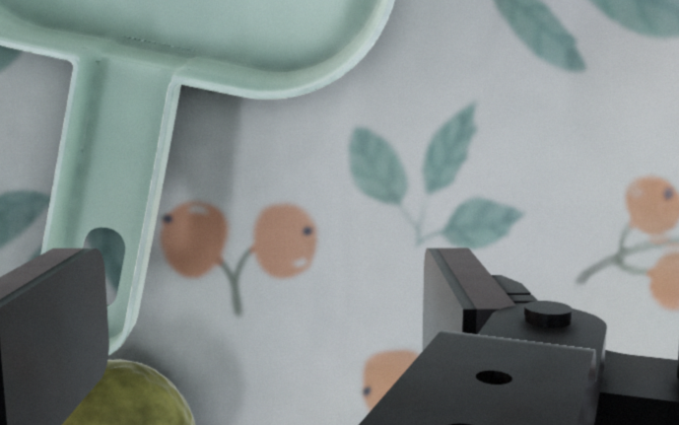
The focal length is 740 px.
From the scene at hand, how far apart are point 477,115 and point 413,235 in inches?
1.65

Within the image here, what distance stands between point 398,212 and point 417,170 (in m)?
0.01

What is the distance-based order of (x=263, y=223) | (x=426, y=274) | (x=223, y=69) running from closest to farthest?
(x=426, y=274), (x=223, y=69), (x=263, y=223)

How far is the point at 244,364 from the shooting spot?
24.2cm

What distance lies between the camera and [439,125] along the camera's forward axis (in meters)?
0.23

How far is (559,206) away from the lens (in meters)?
0.23

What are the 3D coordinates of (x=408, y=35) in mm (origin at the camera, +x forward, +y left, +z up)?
(224, -21, 53)

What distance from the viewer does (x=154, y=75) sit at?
20.4 centimetres

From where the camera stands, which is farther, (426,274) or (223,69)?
(223,69)

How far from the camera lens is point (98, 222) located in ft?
0.67

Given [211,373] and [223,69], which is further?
[211,373]

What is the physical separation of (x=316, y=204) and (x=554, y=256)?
0.08 metres

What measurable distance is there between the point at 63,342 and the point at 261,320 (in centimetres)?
13.4

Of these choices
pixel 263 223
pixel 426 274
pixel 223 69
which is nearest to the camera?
pixel 426 274

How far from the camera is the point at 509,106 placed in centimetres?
22.8

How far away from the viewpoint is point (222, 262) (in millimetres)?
236

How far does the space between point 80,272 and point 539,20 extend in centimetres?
16.3

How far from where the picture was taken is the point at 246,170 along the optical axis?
231mm

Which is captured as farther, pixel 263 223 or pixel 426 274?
pixel 263 223

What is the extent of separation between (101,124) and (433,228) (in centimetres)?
10.4

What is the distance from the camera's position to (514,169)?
23.1 centimetres

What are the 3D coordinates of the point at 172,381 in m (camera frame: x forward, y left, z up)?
(0.243, 0.055, -0.055)

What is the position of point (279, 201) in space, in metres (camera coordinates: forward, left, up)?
(0.233, 0.019, 0.003)
